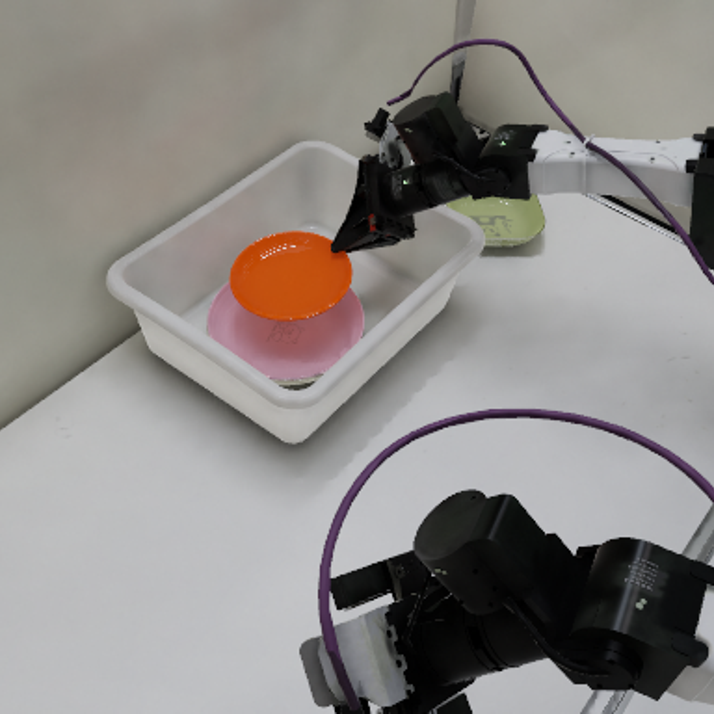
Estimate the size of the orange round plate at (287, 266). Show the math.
Actual span ≈ 15.1 cm
Edges: (232, 290), (349, 261)
Apparent span = √((349 - 232)² + (290 - 261)²) = 121 px
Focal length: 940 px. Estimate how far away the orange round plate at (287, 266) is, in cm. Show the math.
Depth = focal length × actual span / apparent span = 940 × 15.1 / 121 = 117.3 cm
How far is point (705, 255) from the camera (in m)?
1.02
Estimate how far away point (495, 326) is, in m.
1.29
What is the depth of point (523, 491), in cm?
111.1
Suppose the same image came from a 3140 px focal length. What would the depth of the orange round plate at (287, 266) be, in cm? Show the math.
Depth = focal length × actual span / apparent span = 3140 × 15.1 / 121 = 391.9 cm
